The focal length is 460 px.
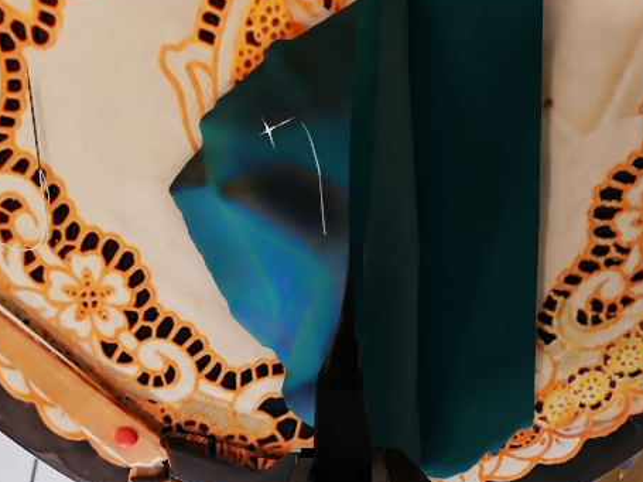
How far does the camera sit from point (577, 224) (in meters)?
0.187

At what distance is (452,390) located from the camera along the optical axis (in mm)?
164

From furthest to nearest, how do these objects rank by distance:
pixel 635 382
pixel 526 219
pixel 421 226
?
pixel 635 382, pixel 526 219, pixel 421 226

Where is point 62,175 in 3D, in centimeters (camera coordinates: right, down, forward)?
(-10.2, -2.5, 19.7)

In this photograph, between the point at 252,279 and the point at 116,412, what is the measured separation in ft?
0.286

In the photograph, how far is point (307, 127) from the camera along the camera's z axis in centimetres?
17.9

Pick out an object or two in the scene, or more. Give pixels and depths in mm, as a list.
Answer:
- teal fabric (351,250): 75 mm

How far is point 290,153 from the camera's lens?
0.181 metres

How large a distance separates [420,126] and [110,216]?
132 millimetres

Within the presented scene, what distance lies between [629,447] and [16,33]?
1.039 ft

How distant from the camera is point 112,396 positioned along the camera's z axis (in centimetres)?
21.1

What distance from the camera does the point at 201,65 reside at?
18.5cm

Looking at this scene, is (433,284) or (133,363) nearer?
(433,284)

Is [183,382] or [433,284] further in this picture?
[183,382]

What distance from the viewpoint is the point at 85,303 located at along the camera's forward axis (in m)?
0.208

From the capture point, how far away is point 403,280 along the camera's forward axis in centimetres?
11.2

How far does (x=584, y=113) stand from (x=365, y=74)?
13.5 centimetres

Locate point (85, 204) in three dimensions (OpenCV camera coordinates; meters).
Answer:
(-0.094, -0.014, 0.199)
